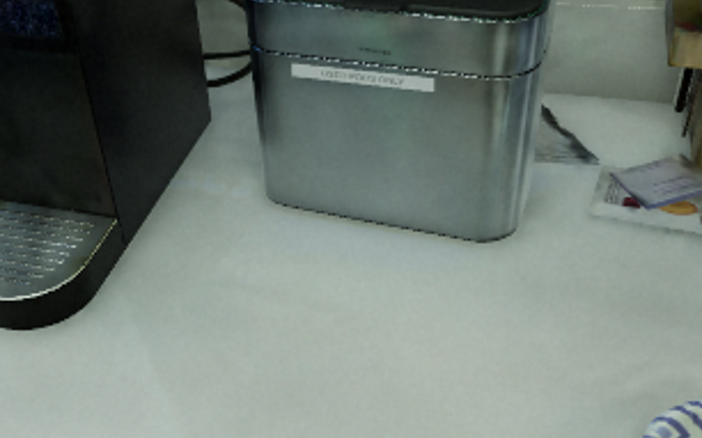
What is the depth separation between the spot at pixel (365, 418) and the spot at pixel (384, 159), the farther of the two?
a: 12 centimetres
b: 4 centimetres
c: 8 centimetres
d: 6 centimetres
Answer: a
Estimate the distance from the camera to the metallic grey bin at (414, 138).
a: 76 centimetres
b: 45 centimetres
c: 129 centimetres
d: 27 centimetres
Answer: a
What is the distance between the camera and the spot at pixel (180, 235)?
a: 53 centimetres
b: 128 centimetres
c: 83 centimetres
d: 198 centimetres
Answer: c
What's the length of the vector from the metallic grey bin at (414, 138) to the spot at pixel (365, 418)?
a: 16 centimetres
b: 24 centimetres
Answer: b
The spot at pixel (675, 24) is how far from the spot at pixel (306, 177)?
a: 24 centimetres
b: 34 centimetres
c: 17 centimetres
Answer: b
Now determine: the spot at pixel (306, 177) or the spot at pixel (214, 21), which is farther from the camera?
a: the spot at pixel (306, 177)
b: the spot at pixel (214, 21)
Answer: b
I'd like to know the distance between the spot at pixel (58, 239) and the spot at pixel (214, 21).
a: 22 centimetres
b: 38 centimetres
c: 65 centimetres
Answer: b
what depth is the spot at pixel (675, 24) at
a: 25 centimetres
b: 13 centimetres
c: 82 centimetres
d: 45 centimetres
Answer: c
